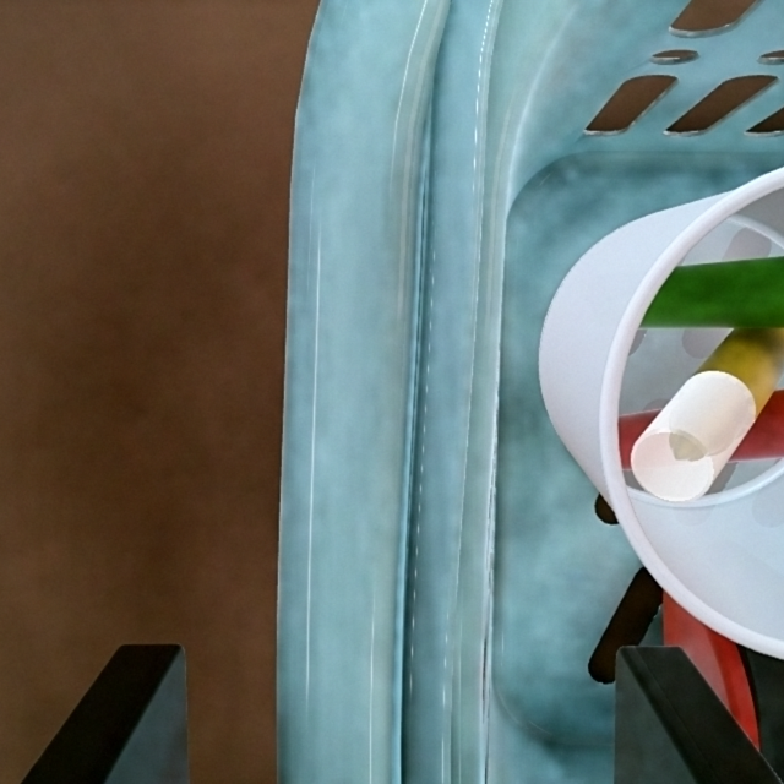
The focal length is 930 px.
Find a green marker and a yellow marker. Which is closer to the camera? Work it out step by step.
Green marker: at (766, 286), depth ≈ 18.8 cm
Yellow marker: at (664, 448), depth ≈ 15.9 cm
Compare the depths: 15.9 < 18.8
Answer: yellow marker
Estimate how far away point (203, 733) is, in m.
0.277
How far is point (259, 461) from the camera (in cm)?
26.6
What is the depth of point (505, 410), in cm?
25.7
